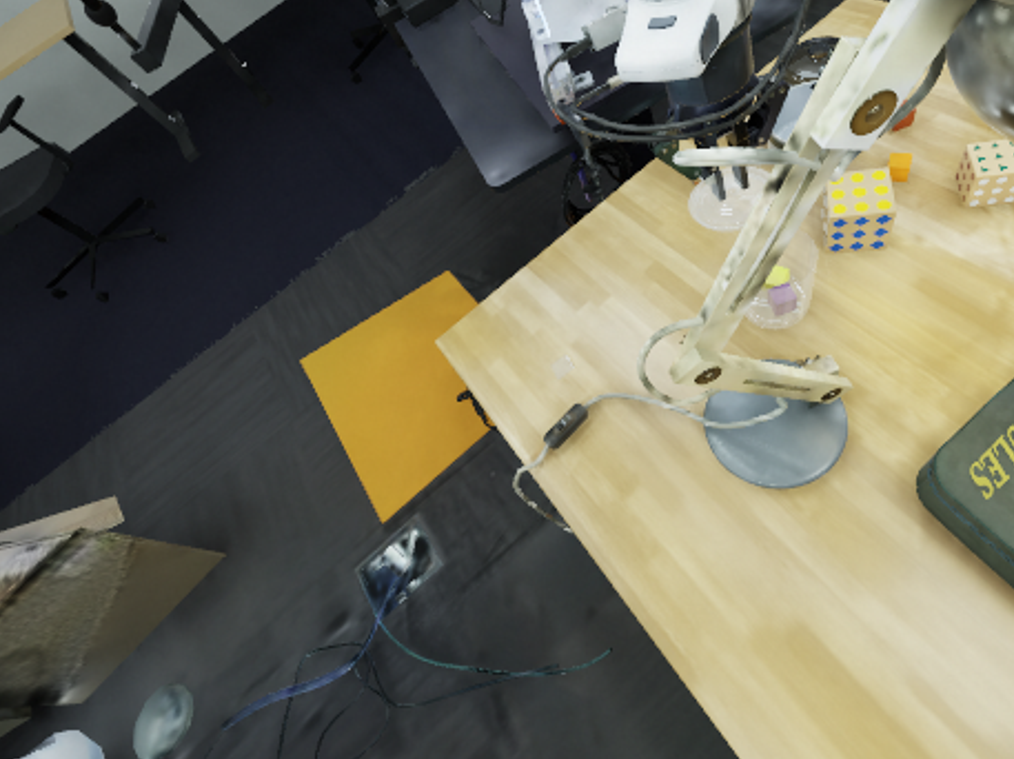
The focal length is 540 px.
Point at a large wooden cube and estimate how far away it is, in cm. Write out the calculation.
Location: (866, 214)
Opposite edges: (854, 171), (862, 250)
Size in pixels = √((862 − 854)² + (250 − 171)²) = 79 px
True size ≈ 9.5 cm
Depth = focal length × true size / size in pixels = 540 × 9.5 / 79 = 64.9 cm
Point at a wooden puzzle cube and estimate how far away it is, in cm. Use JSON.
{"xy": [981, 174], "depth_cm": 61.1}
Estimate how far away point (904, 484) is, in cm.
53.0
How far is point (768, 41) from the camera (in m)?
2.04
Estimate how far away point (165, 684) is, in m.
1.47
